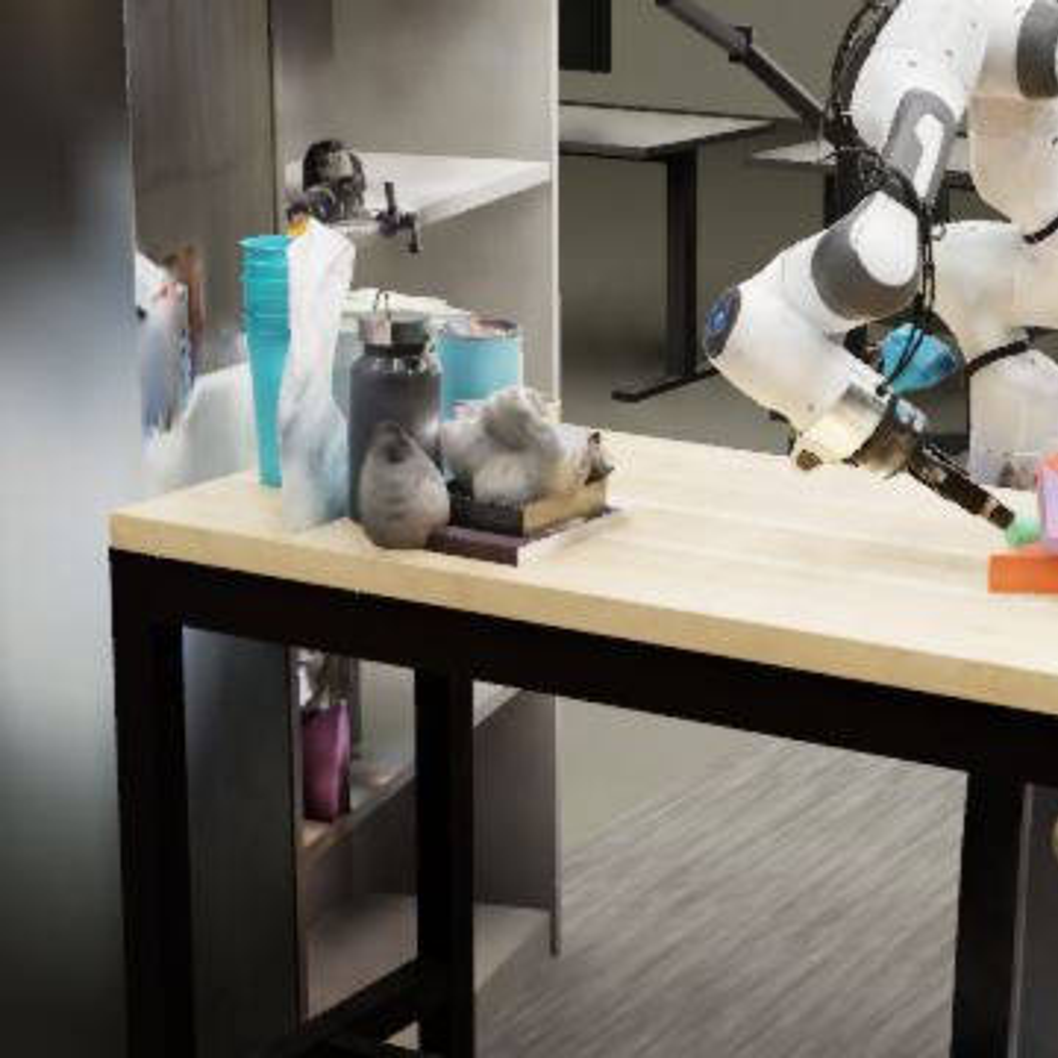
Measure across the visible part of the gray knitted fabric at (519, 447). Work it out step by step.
Physical size ≈ 14.1 cm
Edges: (447, 467), (585, 429)
Apparent size = √((585 - 447)² + (467 - 429)²) = 143 px
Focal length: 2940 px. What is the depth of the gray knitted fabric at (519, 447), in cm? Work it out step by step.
Distance from the camera = focal length · physical size / apparent size = 2940 · 14.1 / 143 = 289.9 cm
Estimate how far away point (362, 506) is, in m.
2.810
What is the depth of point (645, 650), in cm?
270.5
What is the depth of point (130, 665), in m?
2.971
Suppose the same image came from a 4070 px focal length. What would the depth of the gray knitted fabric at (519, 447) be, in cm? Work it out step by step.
Distance from the camera = focal length · physical size / apparent size = 4070 · 14.1 / 143 = 401.3 cm
